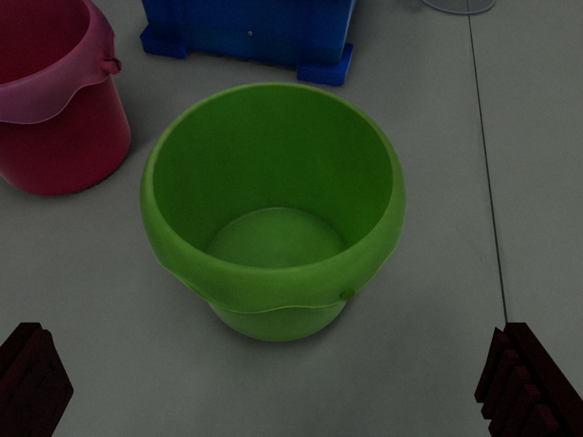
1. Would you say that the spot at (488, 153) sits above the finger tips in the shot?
yes
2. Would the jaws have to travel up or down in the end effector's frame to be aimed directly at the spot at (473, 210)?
down
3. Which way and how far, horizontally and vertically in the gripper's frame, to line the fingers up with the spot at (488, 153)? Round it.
right: 6 in and down: 2 in
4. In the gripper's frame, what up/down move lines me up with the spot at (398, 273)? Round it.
down: 4 in
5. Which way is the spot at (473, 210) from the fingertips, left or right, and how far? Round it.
right: 5 in
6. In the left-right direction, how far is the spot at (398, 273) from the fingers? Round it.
right: 3 in
